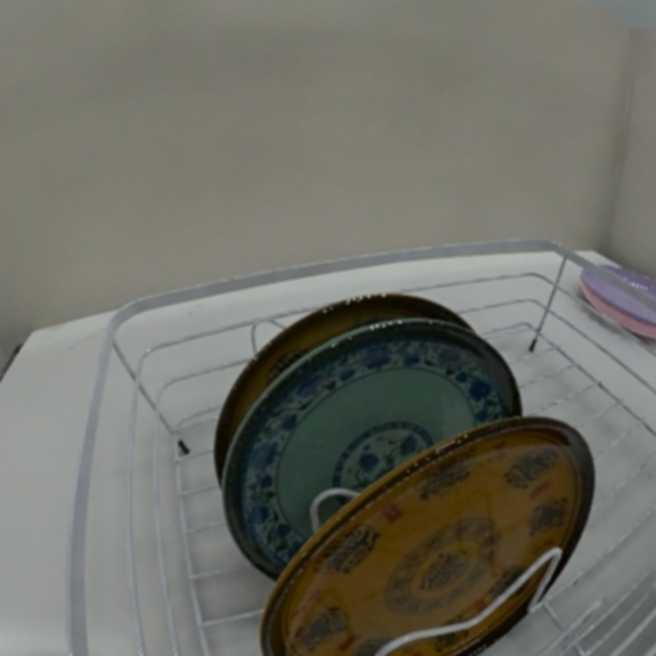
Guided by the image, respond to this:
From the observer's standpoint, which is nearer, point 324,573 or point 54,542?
point 324,573

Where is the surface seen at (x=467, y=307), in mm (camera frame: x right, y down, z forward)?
(176, -28, 443)

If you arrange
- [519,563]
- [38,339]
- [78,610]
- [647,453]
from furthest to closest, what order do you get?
[38,339]
[647,453]
[519,563]
[78,610]

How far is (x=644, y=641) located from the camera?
99mm

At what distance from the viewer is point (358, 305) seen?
145 millimetres

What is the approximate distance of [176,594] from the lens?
17.0 cm

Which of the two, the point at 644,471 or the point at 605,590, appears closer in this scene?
the point at 605,590

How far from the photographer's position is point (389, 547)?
104 millimetres

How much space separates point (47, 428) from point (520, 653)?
0.433 meters

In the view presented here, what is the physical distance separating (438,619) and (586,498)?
8.7 cm

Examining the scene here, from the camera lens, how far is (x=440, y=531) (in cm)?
11.0

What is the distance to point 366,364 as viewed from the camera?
0.476ft

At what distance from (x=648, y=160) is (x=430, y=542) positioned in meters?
0.839

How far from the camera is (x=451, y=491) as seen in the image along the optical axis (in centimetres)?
10.7

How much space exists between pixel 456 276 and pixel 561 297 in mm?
164

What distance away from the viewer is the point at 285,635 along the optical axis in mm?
91

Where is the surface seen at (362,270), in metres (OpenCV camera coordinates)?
(0.051, -0.086, 0.545)
